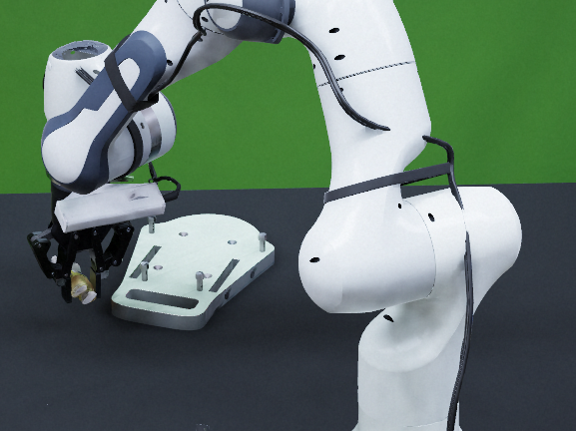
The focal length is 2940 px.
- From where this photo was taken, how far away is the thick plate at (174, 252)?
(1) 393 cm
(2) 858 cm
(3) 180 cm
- 1
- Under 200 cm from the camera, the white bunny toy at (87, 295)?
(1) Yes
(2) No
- 2
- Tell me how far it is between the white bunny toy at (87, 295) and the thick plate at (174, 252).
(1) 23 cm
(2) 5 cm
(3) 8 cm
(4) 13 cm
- 1
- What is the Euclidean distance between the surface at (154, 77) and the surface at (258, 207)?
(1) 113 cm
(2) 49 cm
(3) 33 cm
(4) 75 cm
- 4
